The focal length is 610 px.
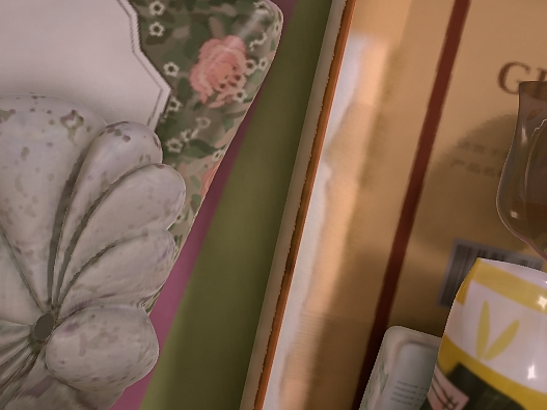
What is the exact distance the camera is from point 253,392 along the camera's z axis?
0.199m

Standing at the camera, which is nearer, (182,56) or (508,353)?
(182,56)

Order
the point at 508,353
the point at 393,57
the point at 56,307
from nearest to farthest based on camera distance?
the point at 56,307 → the point at 508,353 → the point at 393,57

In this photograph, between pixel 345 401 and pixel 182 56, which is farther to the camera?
pixel 345 401

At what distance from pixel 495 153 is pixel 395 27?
5.7 centimetres

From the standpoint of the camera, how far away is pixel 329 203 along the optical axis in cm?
21.7

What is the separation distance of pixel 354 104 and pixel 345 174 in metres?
0.025

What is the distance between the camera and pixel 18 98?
134 millimetres

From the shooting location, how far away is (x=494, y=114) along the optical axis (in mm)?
214

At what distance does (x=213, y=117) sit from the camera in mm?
162

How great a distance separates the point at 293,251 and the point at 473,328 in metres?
0.058

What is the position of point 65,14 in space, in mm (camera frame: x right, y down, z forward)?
(-52, -48, 151)

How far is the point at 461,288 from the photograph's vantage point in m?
0.188

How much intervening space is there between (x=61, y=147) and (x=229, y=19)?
0.056 metres

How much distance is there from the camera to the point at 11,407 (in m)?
0.143

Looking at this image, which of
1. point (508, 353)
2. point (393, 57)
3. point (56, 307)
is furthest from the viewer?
point (393, 57)

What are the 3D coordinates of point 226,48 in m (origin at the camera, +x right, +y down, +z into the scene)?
(-0.012, -0.040, 0.157)

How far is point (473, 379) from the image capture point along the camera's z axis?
0.178m

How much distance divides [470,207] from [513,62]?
0.052 meters

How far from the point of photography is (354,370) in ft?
0.742

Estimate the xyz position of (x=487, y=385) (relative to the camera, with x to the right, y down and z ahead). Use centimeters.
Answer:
(6.2, 5.2, 17.6)

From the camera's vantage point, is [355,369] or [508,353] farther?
[355,369]

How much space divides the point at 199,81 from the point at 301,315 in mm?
103
